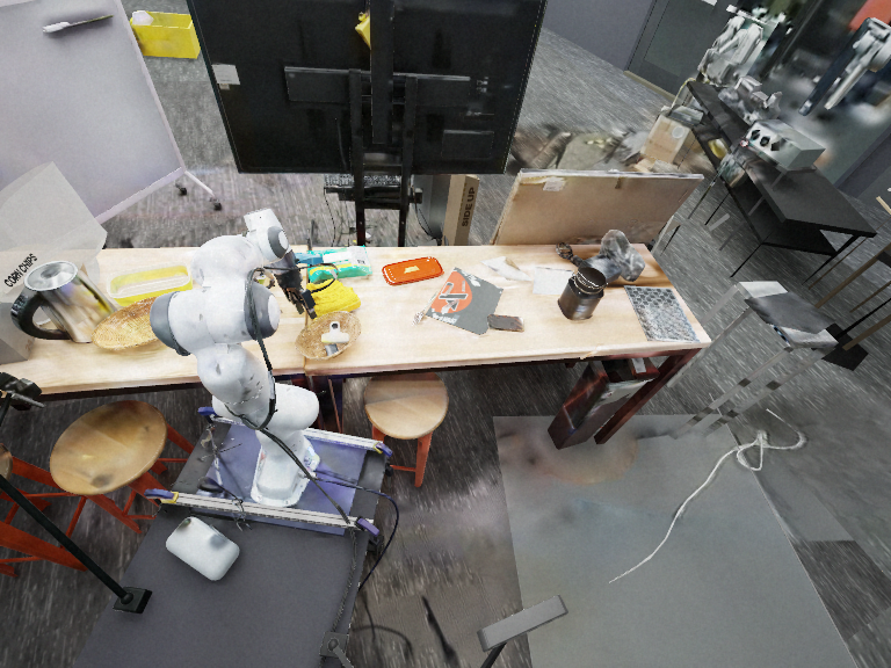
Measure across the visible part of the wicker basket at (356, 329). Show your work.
True size ≈ 22.0 cm
Opposite edges: (301, 354), (357, 317)
Size in pixels = √((357 − 301)² + (354 − 317)²) = 67 px
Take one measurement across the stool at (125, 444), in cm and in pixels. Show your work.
True size ≈ 39.6 cm
Opposite edges: (92, 501), (150, 404)
Size in pixels = √((150 − 92)² + (501 − 404)²) = 113 px
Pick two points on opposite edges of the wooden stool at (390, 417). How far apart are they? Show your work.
True size ≈ 27.9 cm
Opposite edges: (364, 408), (432, 432)
Size in pixels = √((432 − 364)² + (432 − 408)²) = 72 px
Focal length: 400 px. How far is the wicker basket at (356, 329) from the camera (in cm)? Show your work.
Distance from the camera = focal length × true size ÷ size in pixels = 400 × 22.0 ÷ 67 = 131.3 cm
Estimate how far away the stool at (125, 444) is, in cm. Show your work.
Distance from the camera = focal length × true size ÷ size in pixels = 400 × 39.6 ÷ 113 = 140.2 cm
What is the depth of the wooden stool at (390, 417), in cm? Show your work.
Distance from the camera = focal length × true size ÷ size in pixels = 400 × 27.9 ÷ 72 = 155.0 cm
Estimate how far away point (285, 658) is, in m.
0.997
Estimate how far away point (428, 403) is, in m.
1.614
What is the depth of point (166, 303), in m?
0.720
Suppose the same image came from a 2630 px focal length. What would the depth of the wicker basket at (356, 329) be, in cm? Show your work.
Distance from the camera = focal length × true size ÷ size in pixels = 2630 × 22.0 ÷ 67 = 863.6 cm
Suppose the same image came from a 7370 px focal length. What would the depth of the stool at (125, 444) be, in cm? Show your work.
Distance from the camera = focal length × true size ÷ size in pixels = 7370 × 39.6 ÷ 113 = 2582.8 cm
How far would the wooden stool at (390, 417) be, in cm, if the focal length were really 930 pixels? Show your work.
Distance from the camera = focal length × true size ÷ size in pixels = 930 × 27.9 ÷ 72 = 360.4 cm
